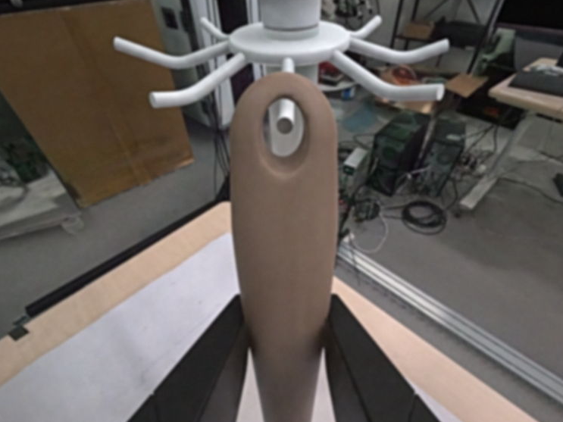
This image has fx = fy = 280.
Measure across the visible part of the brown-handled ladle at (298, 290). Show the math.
Actual span ≈ 2.2 cm
Edges: (239, 292), (331, 290)
Apparent span = √((331 − 239)² + (292 − 290)²) = 92 px
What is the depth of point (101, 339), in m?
0.44
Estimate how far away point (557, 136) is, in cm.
135.2
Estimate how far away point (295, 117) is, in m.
0.10
